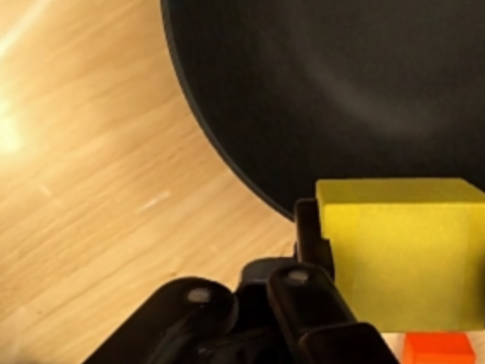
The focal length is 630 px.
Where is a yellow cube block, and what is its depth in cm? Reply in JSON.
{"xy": [394, 278], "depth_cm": 14.2}
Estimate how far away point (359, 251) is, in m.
0.139
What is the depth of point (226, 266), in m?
0.277
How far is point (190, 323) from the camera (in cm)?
10.2
